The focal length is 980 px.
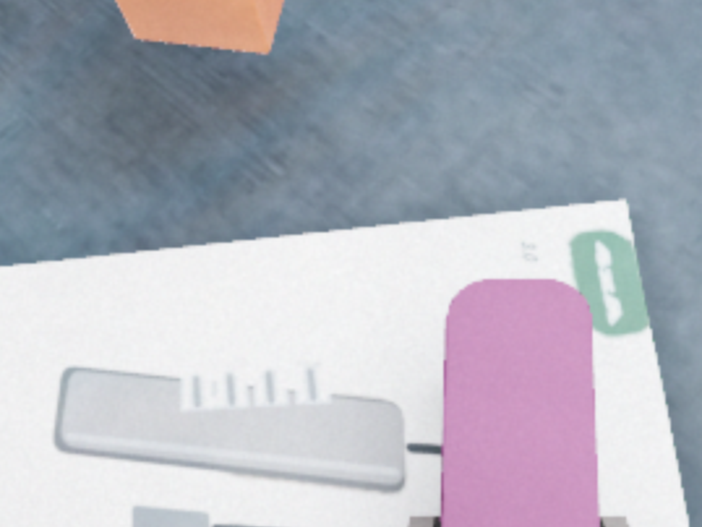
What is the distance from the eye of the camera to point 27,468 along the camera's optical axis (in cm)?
25.2

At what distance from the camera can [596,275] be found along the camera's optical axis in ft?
0.837

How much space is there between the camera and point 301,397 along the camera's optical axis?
250 mm

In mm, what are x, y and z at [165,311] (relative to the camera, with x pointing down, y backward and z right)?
(13, -267, -48)

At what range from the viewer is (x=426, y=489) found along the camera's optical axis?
0.769 feet

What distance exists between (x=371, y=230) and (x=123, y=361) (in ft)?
0.240

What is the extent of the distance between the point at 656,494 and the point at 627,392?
27 mm

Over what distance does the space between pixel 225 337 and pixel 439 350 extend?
5.6cm

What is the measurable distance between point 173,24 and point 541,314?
0.337 ft

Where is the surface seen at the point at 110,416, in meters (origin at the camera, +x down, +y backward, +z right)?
(0.039, -0.255, -0.060)

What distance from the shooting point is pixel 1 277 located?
0.914 ft

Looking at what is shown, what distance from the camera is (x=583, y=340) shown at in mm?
185

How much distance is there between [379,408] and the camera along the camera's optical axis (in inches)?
9.69

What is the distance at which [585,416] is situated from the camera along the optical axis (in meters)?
0.178

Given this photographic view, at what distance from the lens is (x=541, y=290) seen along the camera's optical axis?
192 millimetres

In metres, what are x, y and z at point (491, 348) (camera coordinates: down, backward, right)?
(0.016, -0.187, 0.027)
